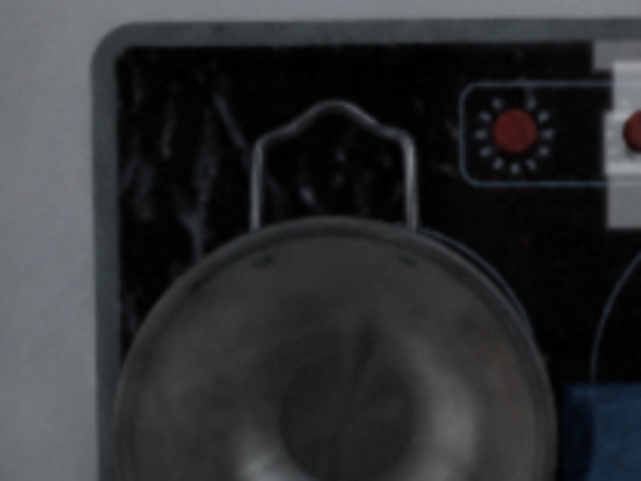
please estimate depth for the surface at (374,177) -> The surface at (374,177) is at a depth of 0.190 meters.
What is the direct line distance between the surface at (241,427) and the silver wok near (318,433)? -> Measured in 3D, the distance from the surface at (241,427) to the silver wok near (318,433) is 0.020 meters.
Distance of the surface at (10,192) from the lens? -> Seen from the camera, the surface at (10,192) lies at a depth of 0.207 meters.
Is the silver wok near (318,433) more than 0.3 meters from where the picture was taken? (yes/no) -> No
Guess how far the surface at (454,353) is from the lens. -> Measured from the camera, the surface at (454,353) is 0.159 meters away.
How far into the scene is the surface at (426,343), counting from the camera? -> Seen from the camera, the surface at (426,343) lies at a depth of 0.163 meters.
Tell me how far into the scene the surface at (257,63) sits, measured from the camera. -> Measured from the camera, the surface at (257,63) is 0.198 meters away.
